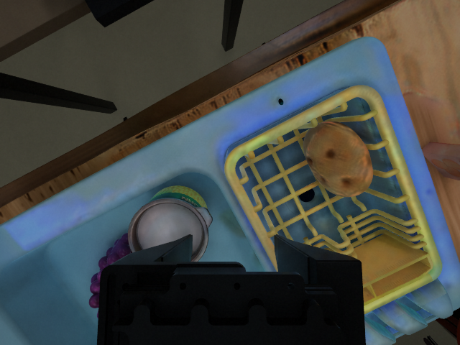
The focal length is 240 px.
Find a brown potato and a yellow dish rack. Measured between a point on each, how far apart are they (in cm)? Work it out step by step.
Brown potato: at (328, 163), depth ≈ 20.1 cm
Yellow dish rack: at (381, 265), depth ≈ 21.5 cm
Difference across the image ≈ 10.4 cm
Depth difference = 21.5 − 20.1 = 1.4 cm
Straight-line distance = √(difference across the image² + depth difference²) = √(10.4² + 1.4²) = 10.5 cm
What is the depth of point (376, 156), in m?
0.207
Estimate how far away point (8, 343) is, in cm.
20.4
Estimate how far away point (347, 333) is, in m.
0.105
